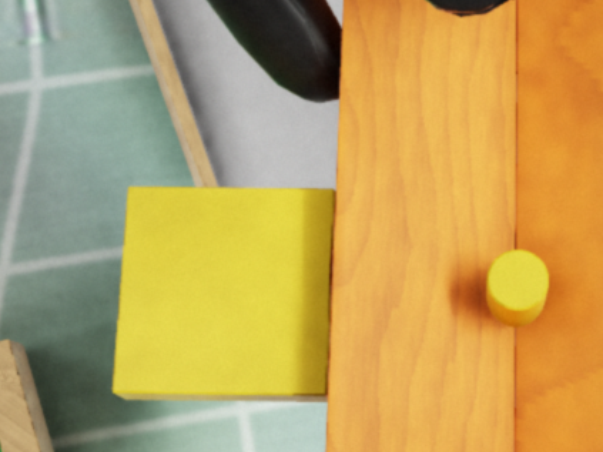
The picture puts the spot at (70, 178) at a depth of thirty-eight centimetres.
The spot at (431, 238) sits twenty-one centimetres from the camera.
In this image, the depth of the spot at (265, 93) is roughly thirty-eight centimetres.
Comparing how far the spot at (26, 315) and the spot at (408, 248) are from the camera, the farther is the spot at (26, 315).
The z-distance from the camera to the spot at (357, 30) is twenty-one centimetres.
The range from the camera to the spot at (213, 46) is thirty-eight centimetres.
